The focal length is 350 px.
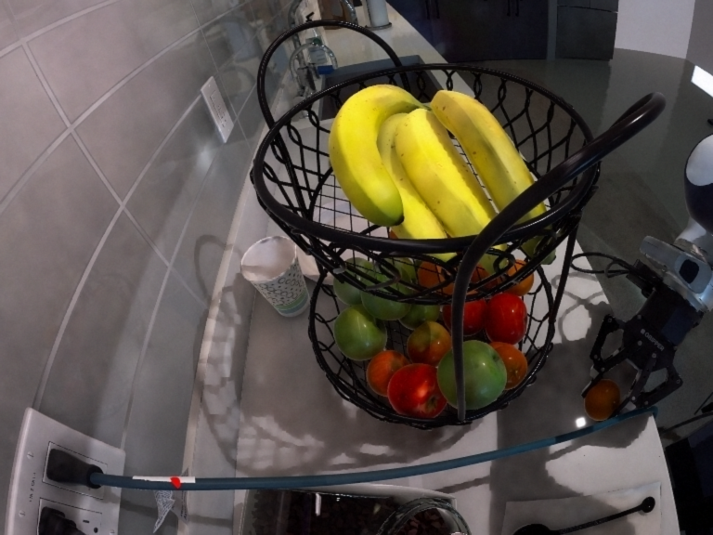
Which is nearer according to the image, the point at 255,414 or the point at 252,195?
the point at 255,414

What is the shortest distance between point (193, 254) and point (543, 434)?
0.524 m

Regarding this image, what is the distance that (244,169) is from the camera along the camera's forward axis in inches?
26.38

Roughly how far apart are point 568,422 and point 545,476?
0.079 meters

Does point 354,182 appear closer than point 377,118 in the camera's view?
Yes

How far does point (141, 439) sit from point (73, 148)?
0.291 metres

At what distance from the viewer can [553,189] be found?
10.7 cm

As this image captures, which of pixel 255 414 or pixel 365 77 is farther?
pixel 255 414

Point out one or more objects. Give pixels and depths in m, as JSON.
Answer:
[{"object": "yellow bananas", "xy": [426, 177], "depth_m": 0.232}, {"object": "white patterned cup", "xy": [276, 258], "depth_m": 0.551}, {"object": "orange", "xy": [602, 403], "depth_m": 0.329}]

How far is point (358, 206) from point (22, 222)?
0.871ft

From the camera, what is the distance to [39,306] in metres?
0.194

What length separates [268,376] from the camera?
1.646ft

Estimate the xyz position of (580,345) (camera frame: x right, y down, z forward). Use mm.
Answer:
(326, 114, 431)

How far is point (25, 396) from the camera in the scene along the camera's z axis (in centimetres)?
16.3

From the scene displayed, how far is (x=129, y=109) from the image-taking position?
1.061ft

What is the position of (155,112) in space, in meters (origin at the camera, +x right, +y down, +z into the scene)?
(-0.262, -0.202, 0.376)

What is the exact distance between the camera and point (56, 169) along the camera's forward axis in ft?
0.721

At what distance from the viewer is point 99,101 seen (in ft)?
0.893
